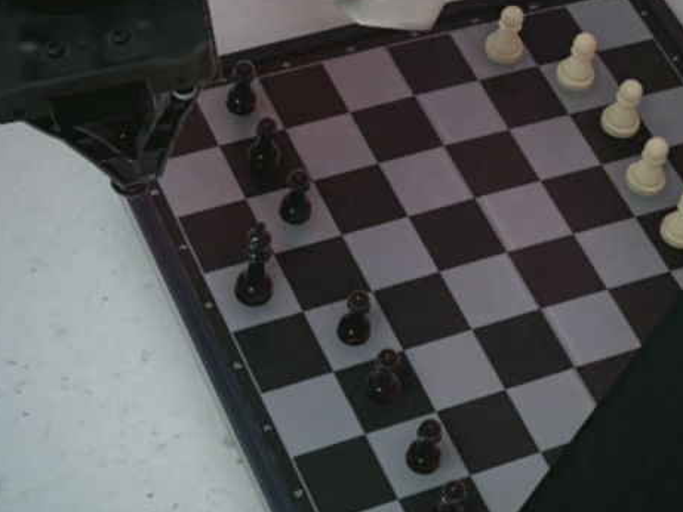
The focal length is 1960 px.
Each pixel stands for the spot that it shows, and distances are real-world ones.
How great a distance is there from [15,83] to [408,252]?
0.23m

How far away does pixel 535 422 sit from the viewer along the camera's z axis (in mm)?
677

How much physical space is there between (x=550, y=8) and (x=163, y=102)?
0.866 ft

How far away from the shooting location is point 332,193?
73.0 centimetres

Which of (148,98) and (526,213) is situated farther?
(526,213)

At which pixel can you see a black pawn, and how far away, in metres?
[380, 386], 0.670 metres

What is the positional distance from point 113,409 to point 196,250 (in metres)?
0.07

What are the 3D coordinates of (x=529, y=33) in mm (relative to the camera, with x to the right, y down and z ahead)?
(76, -91, 795)

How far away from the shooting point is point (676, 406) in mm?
274

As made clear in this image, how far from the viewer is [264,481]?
25.56 inches

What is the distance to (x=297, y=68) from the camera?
76.7cm

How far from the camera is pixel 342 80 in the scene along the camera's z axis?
76.6 cm

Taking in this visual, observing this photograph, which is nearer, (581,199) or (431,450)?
(431,450)

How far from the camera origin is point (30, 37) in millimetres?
535

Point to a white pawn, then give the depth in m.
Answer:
(615,116), 0.761 m

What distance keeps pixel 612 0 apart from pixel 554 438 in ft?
0.73

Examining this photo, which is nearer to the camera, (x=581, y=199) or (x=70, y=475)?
(x=70, y=475)

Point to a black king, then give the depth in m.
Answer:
(258,287), 0.689 m

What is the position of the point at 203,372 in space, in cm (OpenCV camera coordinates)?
(-4.8, 4.1, 68.5)

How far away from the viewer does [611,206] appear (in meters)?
0.74
